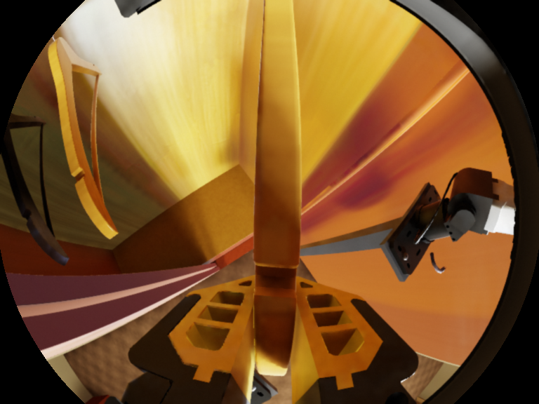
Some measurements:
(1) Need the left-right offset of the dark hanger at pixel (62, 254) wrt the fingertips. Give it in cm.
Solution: left: 23.5
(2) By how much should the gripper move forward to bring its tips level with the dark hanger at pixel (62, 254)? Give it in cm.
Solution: 0.6
